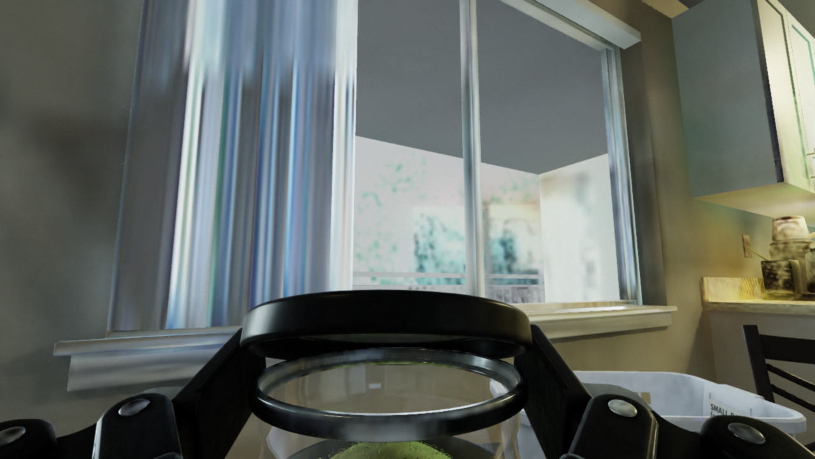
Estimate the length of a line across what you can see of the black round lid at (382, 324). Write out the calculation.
Real size ≈ 6.8 cm
Endpoints: (243, 325), (529, 324)
Size in pixels = sqrt((529 - 243)^2 + (325 - 324)^2) = 286 px
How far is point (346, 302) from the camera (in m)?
0.077
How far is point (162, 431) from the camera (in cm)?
6.6
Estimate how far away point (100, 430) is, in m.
0.066
